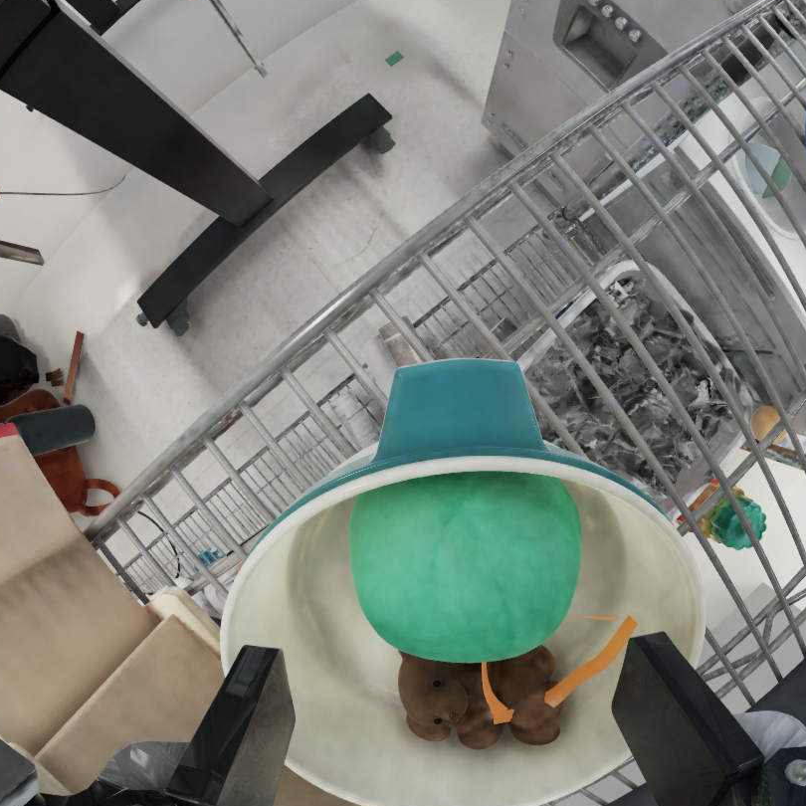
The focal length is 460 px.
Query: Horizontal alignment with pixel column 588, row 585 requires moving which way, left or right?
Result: right
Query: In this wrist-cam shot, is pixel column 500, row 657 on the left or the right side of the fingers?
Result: right
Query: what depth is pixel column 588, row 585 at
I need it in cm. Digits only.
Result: 14
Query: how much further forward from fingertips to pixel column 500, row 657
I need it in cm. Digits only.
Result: 2
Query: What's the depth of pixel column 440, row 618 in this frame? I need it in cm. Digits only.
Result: 9
